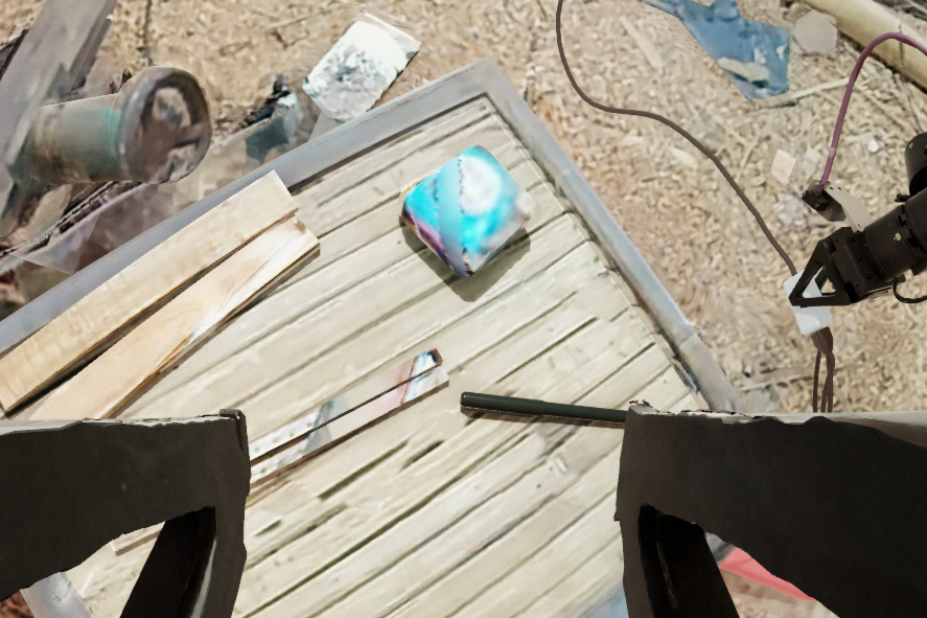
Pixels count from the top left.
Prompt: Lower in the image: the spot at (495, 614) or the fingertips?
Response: the spot at (495, 614)

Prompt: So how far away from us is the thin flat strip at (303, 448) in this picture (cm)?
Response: 33.8 centimetres

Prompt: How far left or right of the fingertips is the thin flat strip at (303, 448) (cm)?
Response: left by 7.4 centimetres

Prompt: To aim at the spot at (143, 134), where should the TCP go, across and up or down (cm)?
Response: left by 21.5 centimetres; up by 3.7 centimetres

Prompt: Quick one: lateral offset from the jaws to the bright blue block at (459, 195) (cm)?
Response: right by 0.6 centimetres

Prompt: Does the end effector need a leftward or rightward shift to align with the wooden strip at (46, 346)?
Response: left

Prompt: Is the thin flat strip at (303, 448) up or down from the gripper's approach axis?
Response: down

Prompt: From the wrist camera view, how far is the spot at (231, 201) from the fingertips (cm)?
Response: 31.7 centimetres

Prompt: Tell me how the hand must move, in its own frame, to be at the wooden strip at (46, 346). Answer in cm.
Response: left by 21.5 centimetres; down by 6.9 centimetres; forward by 23.1 centimetres

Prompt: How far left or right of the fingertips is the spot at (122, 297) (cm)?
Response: left by 17.5 centimetres

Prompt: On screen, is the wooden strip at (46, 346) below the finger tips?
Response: no

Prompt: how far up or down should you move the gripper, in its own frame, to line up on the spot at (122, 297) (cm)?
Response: down by 4.8 centimetres

